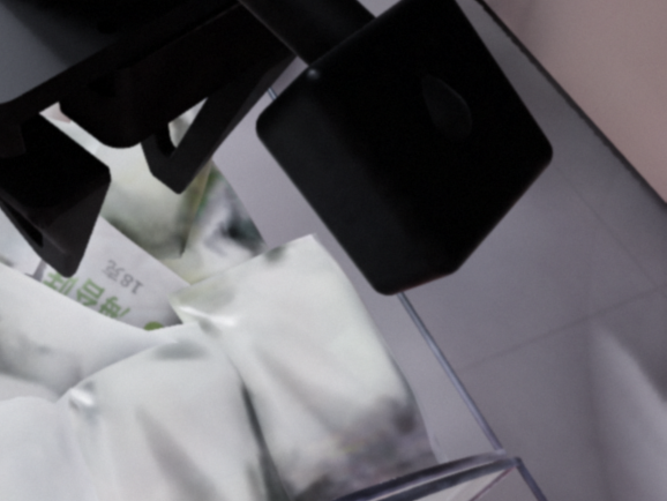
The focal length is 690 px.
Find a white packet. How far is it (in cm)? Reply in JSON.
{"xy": [309, 353], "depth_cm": 27.2}
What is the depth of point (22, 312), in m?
0.255
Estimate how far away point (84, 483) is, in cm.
23.0
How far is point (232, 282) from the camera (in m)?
0.298
